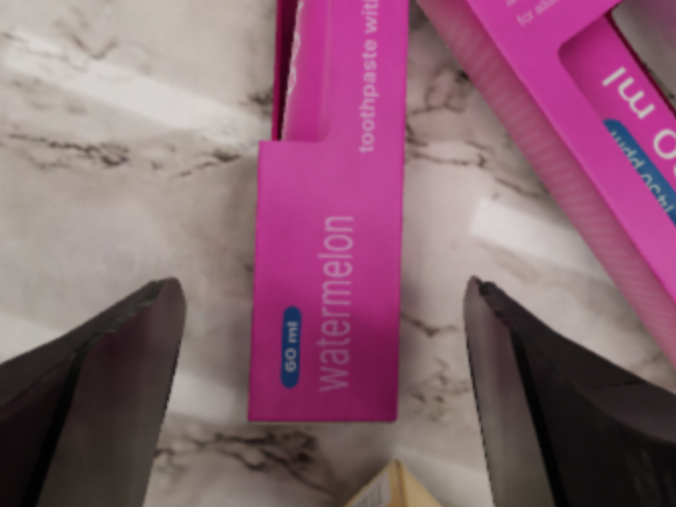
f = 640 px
Ranking the point at 55,439 and the pink toothpaste box at 334,184 by depth, the farther comes out as the pink toothpaste box at 334,184.
Looking at the point at 39,471 and the point at 212,248, what sits nearer the lens is the point at 39,471.
From the point at 662,445 to the pink toothpaste box at 334,184 it is 9.4 cm.
A straight line from the point at 590,487 to the point at 39,471 would be 7.3 cm long.
Of the point at 5,286 and the point at 644,415, the camera is closer to the point at 644,415.
As the crow flies, the point at 212,248 to the point at 55,439 is 9.0 cm.
From where the picture was taken, the point at 590,487 is about 8.0 cm away.
